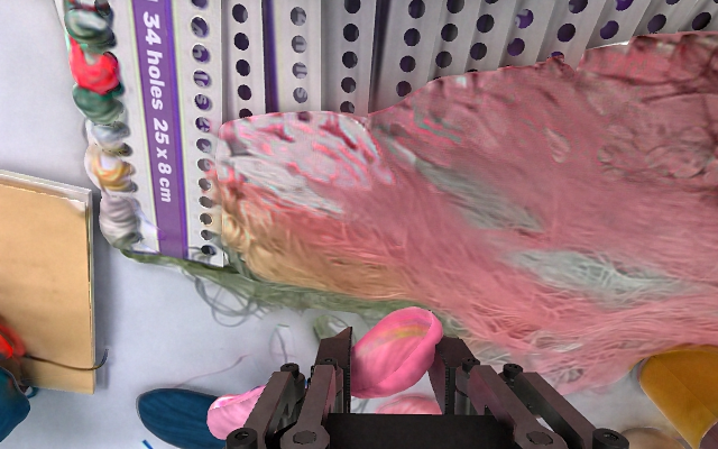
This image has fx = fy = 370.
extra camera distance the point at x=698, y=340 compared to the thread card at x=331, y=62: 122 millimetres
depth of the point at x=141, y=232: 279 millimetres
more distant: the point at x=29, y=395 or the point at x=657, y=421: The point at x=657, y=421
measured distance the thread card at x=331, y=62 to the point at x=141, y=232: 188 millimetres
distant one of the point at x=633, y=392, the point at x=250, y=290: The point at x=633, y=392
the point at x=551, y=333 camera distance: 334 millimetres
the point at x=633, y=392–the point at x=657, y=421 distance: 67 millimetres
